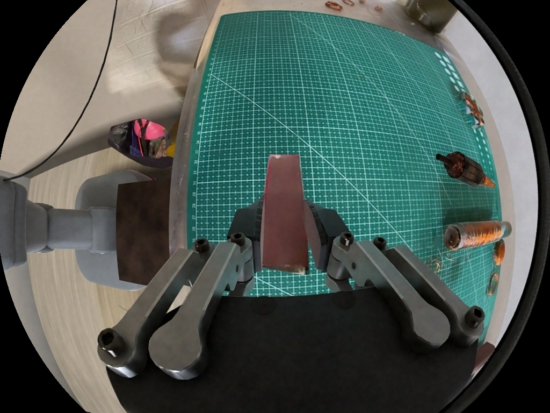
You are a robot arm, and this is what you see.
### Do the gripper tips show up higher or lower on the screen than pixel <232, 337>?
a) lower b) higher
b

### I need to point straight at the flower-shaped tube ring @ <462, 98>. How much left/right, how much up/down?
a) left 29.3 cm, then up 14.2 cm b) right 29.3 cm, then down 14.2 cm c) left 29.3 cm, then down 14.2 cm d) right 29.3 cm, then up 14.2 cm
d

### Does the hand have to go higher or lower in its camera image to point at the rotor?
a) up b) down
a

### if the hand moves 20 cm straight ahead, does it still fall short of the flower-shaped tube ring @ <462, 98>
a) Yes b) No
b

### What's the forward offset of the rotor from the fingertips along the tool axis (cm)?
1.6 cm

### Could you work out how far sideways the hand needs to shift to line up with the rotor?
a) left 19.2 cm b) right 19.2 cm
b

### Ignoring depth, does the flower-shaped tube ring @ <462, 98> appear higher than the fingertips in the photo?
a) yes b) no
a

